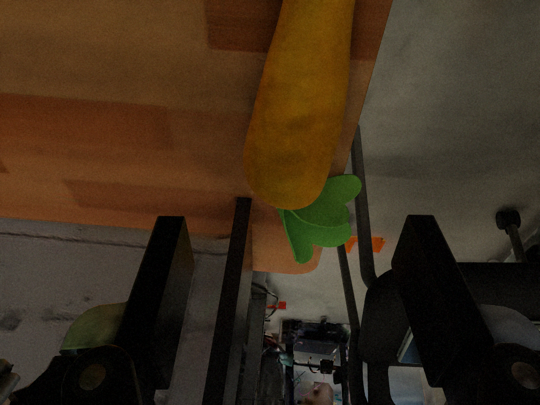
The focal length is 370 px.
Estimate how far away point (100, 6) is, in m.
0.13
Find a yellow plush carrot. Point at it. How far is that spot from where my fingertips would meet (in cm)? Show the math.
Where the fingertips would meet: at (294, 222), depth ≈ 10.9 cm
Yellow plush carrot: at (292, 90), depth ≈ 12.3 cm
Ahead = object depth − fingertip depth = 12.3 − 10.9 = 1.4 cm
Right of the fingertips ≈ 0.1 cm
Down from the fingertips ≈ -4.3 cm
Total distance = √(ahead² + right² + down²) = √(1.4² + 0.1² + (-4.3)²) = 4.5 cm
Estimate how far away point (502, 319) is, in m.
0.08
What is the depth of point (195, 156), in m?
0.19
